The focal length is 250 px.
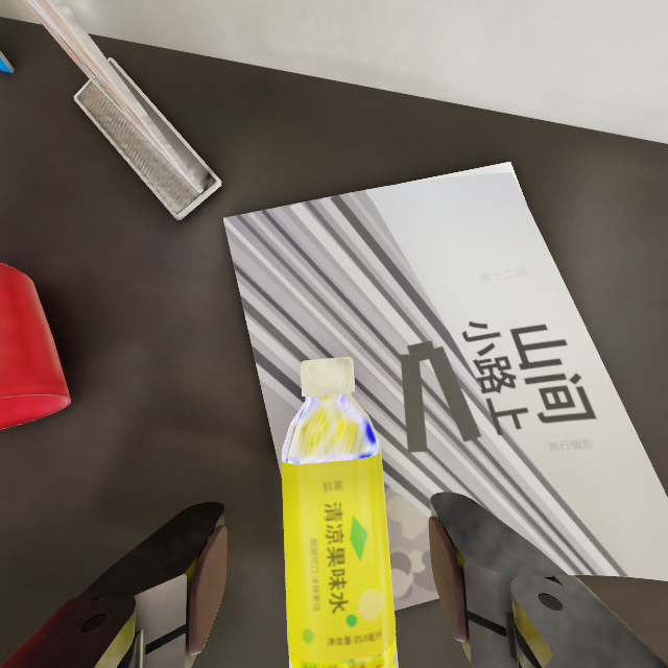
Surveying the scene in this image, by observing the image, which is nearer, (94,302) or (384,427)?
(384,427)

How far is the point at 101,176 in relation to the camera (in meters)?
0.214

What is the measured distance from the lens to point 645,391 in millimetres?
192

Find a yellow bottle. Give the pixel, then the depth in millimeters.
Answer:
[351,571], 121 millimeters

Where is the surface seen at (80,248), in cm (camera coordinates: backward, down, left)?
(-20.6, -6.9, 20.5)

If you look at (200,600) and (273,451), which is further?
(273,451)

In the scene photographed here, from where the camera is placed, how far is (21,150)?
0.217m

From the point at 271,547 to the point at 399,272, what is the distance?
0.218 m

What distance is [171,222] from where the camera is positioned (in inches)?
8.23

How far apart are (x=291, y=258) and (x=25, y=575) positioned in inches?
11.42

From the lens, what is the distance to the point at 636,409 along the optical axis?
190mm

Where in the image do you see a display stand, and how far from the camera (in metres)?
(183, 167), 0.180 metres

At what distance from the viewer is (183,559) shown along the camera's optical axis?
89 mm

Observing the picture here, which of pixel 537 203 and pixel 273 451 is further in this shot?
pixel 537 203

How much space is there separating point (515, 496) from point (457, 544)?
0.371 ft

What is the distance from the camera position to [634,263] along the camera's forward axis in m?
0.205

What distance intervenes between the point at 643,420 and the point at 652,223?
159mm

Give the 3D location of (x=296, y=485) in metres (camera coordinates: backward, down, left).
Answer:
(-0.127, 0.076, 0.018)

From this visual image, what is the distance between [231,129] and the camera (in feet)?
0.721
